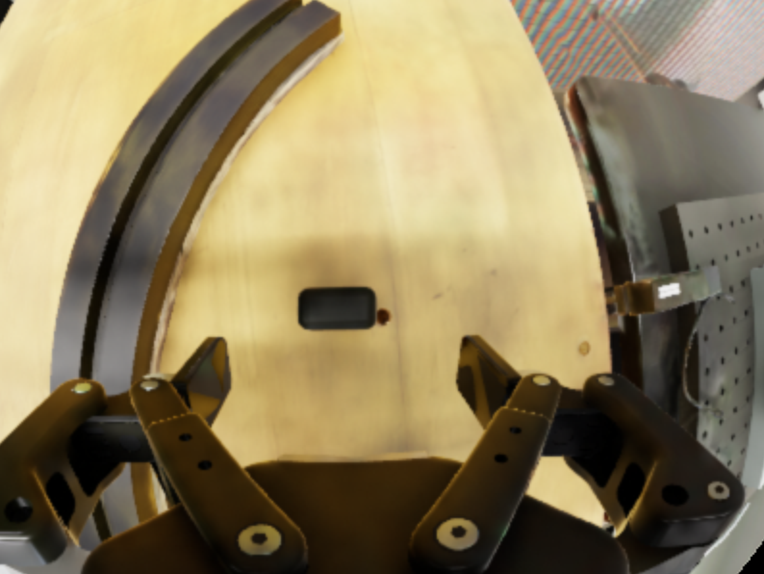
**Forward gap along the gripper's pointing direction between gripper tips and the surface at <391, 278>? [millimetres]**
63 mm or so.

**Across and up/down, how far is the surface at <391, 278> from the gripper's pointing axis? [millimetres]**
The sideways and vertical offset from the gripper's axis to the surface at <391, 278> is 28 mm to the right and 13 mm up.

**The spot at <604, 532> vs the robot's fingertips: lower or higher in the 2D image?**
The spot at <604, 532> is lower in the 2D image.

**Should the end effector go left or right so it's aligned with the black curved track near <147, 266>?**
Easy: left.

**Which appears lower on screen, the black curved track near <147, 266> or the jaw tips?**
The jaw tips are lower in the photo.

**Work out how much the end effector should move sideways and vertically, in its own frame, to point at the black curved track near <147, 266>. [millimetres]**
To line the gripper up with the black curved track near <147, 266> in its own frame, it should move 100 mm to the left and 23 mm up.

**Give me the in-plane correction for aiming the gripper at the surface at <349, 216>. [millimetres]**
Approximately 5 mm to the right and 45 mm up.

